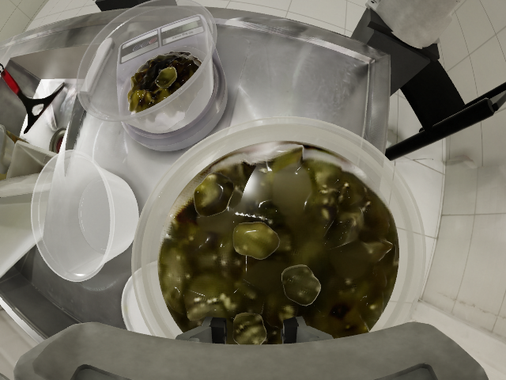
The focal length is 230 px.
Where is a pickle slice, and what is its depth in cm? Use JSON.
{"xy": [204, 197], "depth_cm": 13.8}
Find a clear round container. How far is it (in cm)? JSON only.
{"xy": [110, 55], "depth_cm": 20.5}
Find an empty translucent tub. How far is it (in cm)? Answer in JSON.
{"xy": [69, 217], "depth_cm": 27.4}
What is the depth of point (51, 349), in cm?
5.2
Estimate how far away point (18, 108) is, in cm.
45.4
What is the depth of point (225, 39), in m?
0.316
